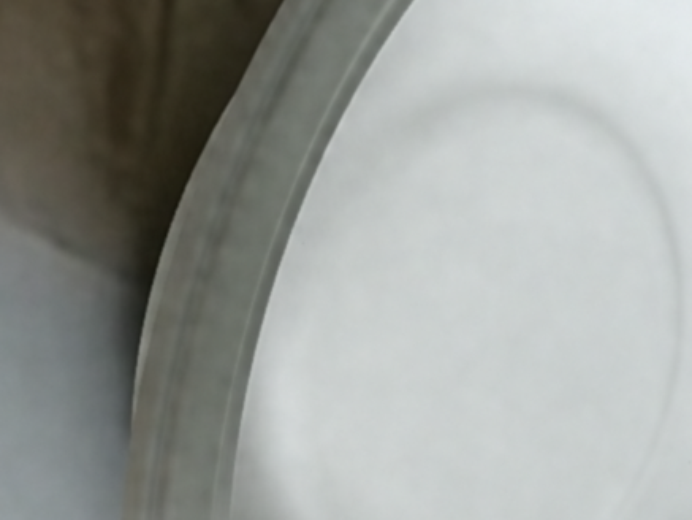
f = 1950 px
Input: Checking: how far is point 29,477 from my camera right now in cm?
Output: around 17.1 cm
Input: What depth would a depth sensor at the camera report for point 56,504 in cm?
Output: around 17.4 cm
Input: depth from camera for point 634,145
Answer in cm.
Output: around 20.8 cm
